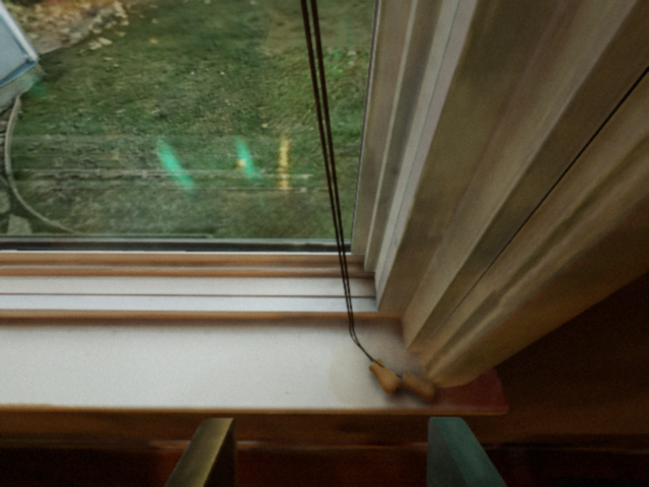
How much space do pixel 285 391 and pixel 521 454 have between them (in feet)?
4.038

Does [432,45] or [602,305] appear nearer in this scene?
[432,45]

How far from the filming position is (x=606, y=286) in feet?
0.459

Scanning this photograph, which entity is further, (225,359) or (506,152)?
(225,359)

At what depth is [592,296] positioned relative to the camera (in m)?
0.148

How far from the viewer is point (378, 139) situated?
8.84 inches

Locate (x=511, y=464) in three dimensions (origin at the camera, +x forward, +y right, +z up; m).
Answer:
(1.062, 0.652, -0.769)

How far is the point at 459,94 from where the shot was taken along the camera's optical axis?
0.458 ft

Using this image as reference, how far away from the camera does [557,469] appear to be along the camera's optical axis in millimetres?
1053

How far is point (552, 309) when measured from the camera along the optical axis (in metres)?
0.157

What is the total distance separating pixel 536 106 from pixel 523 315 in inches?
4.09

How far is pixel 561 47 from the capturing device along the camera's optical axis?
0.110 m

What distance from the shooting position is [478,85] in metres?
0.136

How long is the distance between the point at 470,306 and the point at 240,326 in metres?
0.237

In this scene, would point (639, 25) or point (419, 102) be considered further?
point (419, 102)

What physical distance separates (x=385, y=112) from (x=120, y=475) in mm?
1430

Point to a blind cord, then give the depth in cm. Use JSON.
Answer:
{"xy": [413, 385], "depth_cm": 28.8}

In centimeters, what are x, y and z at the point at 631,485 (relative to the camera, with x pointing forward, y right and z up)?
(64.7, 65.2, -51.4)
